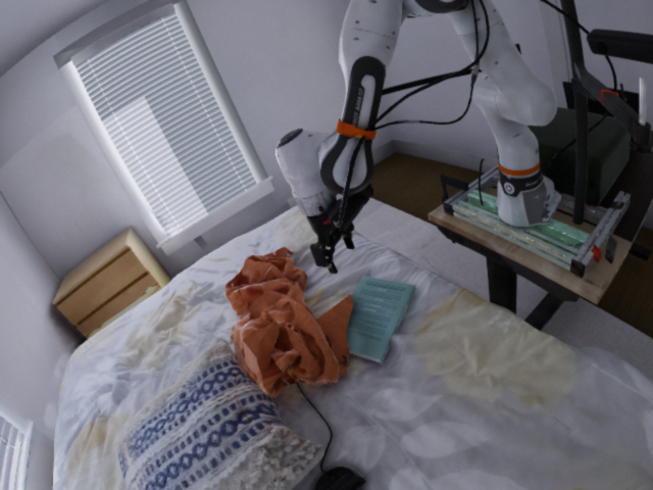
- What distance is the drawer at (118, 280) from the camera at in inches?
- About 79.7in
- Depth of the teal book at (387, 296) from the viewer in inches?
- About 33.4in
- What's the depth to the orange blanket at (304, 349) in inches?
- About 26.6in
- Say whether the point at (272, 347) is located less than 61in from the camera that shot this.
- Yes
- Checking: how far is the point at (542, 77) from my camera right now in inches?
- About 58.4in
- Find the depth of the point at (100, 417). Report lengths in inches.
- About 33.3in
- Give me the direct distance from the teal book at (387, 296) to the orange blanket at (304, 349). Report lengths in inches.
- About 11.3in
